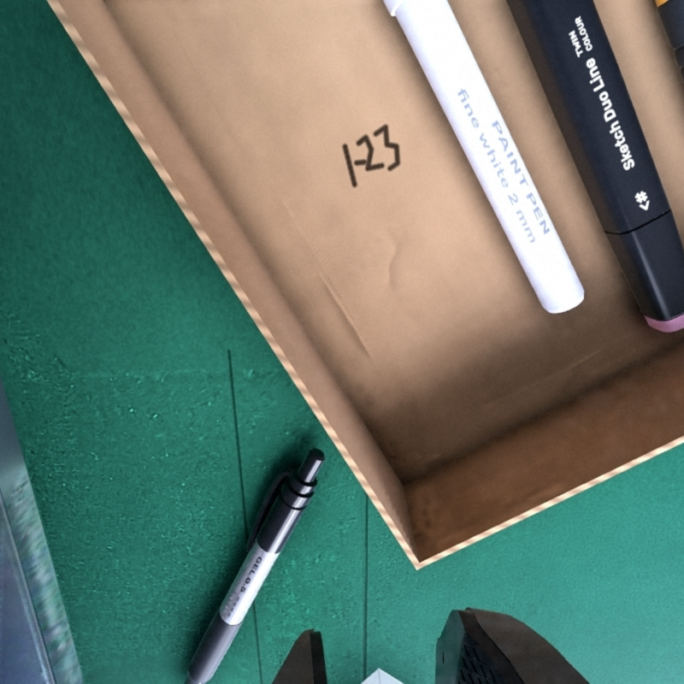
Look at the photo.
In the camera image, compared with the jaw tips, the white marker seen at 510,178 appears higher.
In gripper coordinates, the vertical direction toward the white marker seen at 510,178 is up.
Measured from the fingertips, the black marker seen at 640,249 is 127 millimetres away.
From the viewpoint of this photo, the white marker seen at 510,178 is 127 millimetres away.
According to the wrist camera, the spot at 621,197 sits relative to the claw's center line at 90 millimetres up.
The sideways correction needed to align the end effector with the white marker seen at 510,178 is 41 millimetres right.
